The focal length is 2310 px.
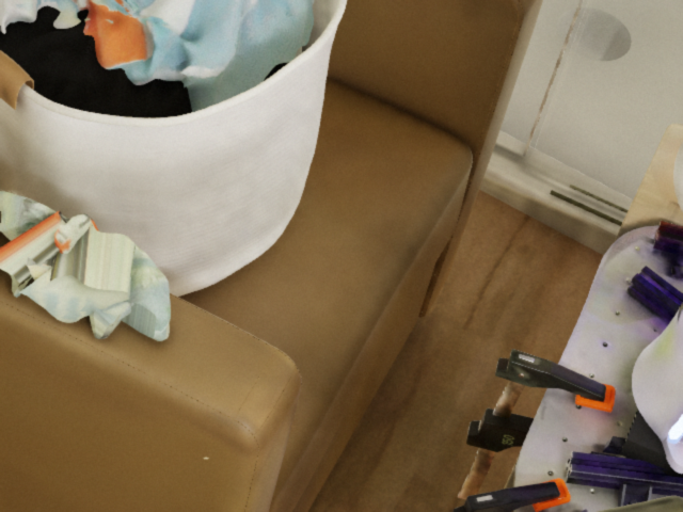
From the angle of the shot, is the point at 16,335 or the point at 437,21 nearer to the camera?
the point at 16,335

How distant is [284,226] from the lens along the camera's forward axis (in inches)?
98.20

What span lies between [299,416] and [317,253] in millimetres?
212

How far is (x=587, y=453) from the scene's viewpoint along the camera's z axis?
2.056 m

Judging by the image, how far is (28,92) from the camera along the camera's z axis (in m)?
2.160

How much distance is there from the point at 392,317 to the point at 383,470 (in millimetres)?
359

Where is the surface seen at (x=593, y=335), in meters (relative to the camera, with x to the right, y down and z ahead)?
(0.237, 0.075, 2.168)

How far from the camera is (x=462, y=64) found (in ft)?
8.579

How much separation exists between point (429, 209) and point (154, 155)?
516 millimetres

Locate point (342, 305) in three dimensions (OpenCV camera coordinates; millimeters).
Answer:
(1, 54, 2516)

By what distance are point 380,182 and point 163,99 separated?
412 millimetres

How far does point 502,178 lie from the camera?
320.6 centimetres

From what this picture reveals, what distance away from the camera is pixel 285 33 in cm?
232.8

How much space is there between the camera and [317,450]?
2505 mm

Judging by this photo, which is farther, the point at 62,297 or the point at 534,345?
the point at 534,345

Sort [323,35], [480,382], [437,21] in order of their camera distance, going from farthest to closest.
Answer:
[480,382] > [437,21] > [323,35]

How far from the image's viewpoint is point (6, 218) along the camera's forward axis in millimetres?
2155
